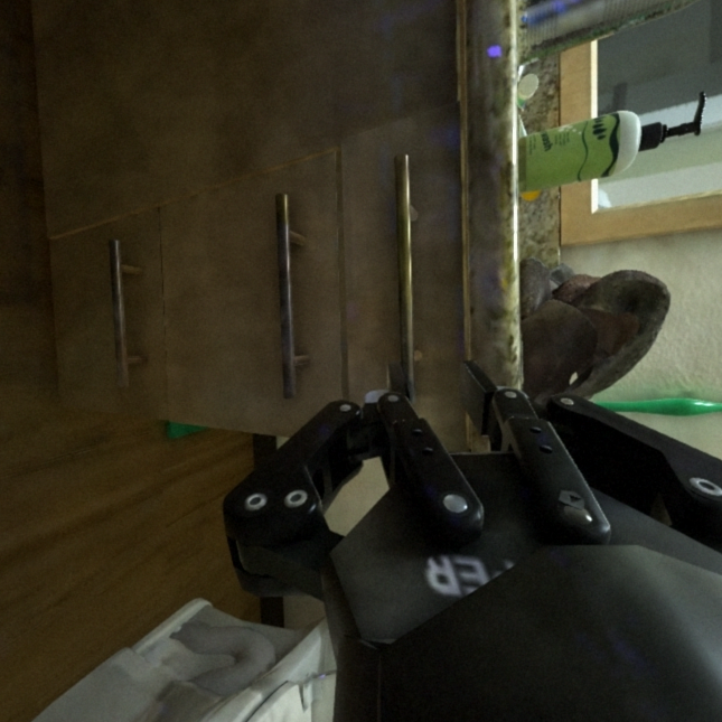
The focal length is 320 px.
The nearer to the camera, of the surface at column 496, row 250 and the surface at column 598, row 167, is the surface at column 496, row 250.
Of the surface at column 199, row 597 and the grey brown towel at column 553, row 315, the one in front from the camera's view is the grey brown towel at column 553, row 315.
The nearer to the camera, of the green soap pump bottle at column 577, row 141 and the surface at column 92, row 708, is the green soap pump bottle at column 577, row 141.
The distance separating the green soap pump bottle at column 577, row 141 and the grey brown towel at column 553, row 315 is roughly 22.0 cm.
